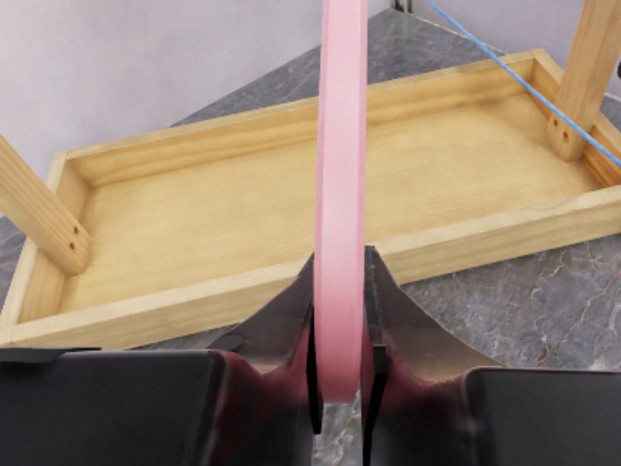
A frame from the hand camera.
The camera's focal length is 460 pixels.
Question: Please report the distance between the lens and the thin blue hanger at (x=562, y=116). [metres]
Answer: That's 0.348 m.

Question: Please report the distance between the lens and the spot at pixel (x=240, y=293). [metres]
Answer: That's 0.385 m.

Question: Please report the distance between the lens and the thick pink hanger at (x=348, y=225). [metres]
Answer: That's 0.067 m.

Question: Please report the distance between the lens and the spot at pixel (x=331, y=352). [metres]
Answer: That's 0.073 m.

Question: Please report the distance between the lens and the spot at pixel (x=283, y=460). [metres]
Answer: That's 0.066 m.

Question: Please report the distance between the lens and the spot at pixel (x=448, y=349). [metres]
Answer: That's 0.073 m.

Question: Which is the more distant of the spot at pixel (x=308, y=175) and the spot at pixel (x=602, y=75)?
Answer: The spot at pixel (x=308, y=175) is further.

